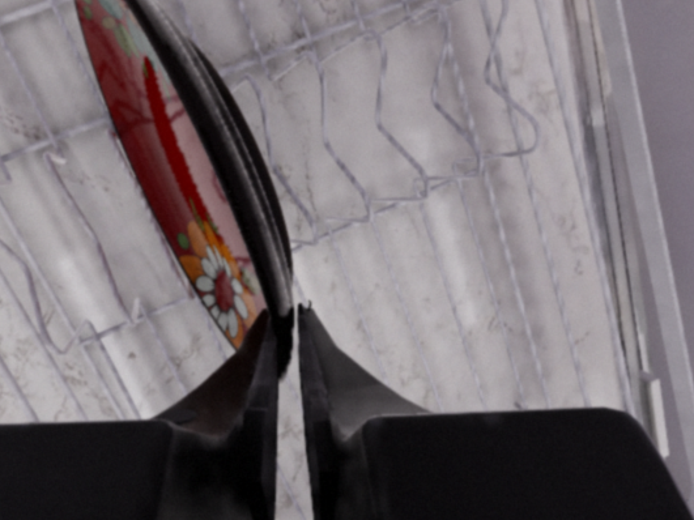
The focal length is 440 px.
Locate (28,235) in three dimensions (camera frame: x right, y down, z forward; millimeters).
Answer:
(-196, -15, 244)

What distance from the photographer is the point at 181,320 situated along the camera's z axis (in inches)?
11.10

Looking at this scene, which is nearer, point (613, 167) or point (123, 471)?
point (123, 471)

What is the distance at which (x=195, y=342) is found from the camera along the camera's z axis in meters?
0.288

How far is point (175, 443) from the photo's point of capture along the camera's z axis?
0.033 meters

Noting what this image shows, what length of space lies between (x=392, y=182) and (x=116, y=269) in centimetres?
18.9

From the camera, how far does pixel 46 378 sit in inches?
10.45

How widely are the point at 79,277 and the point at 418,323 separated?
23.3 centimetres

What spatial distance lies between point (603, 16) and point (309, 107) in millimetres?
153

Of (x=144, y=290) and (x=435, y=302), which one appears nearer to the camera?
(x=144, y=290)

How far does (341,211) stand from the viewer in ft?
0.971

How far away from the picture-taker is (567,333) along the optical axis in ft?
0.981

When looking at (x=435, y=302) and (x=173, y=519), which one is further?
(x=435, y=302)

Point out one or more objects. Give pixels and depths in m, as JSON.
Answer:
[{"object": "red floral plate", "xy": [179, 182], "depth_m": 0.202}]

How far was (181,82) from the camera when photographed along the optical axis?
8.8 centimetres

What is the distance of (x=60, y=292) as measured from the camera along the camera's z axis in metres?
0.257

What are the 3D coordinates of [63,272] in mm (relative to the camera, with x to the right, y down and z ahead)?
(-179, 7, 254)

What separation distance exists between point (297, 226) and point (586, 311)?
23.8cm
